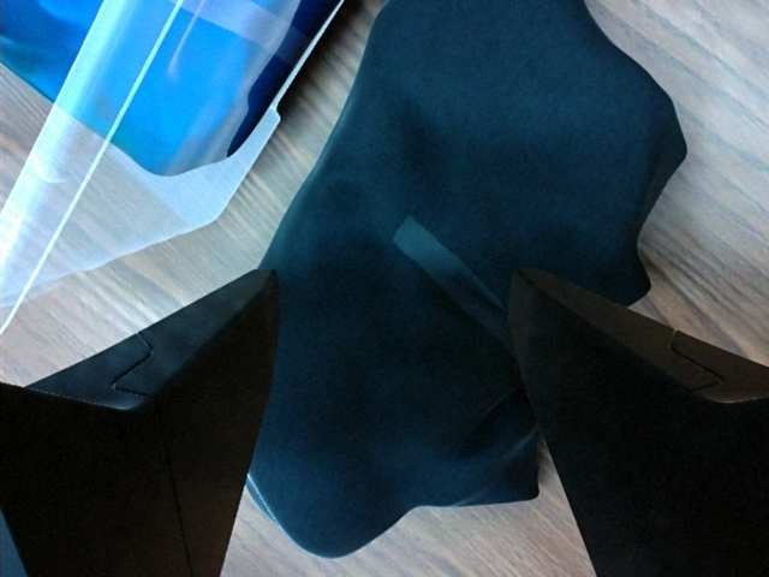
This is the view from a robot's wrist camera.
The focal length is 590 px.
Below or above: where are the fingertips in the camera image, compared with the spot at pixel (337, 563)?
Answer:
The fingertips appear above the spot at pixel (337, 563) in the camera image.
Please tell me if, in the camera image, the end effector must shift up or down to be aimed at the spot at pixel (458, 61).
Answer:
It's up.
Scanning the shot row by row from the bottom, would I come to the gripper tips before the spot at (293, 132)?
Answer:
Yes.
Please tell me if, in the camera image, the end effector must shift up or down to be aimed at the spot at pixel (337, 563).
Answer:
It's down.
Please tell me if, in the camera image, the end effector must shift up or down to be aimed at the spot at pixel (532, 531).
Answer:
It's down.
